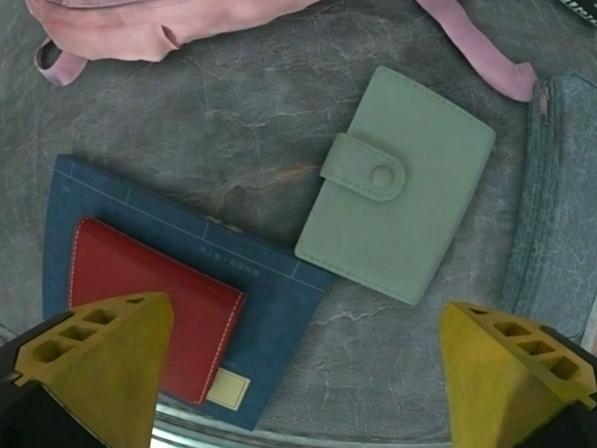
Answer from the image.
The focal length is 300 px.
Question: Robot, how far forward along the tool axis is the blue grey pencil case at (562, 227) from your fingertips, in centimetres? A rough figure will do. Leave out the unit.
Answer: 3

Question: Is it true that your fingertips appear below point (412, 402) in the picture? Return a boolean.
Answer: False

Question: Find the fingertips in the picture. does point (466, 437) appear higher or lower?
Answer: Lower

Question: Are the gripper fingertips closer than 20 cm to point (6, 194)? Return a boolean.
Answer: False

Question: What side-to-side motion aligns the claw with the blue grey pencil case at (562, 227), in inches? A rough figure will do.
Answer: right: 5

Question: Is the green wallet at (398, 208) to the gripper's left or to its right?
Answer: right

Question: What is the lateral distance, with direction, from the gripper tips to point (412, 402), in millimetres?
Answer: right: 73

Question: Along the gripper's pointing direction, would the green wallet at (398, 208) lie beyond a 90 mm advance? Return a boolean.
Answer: False

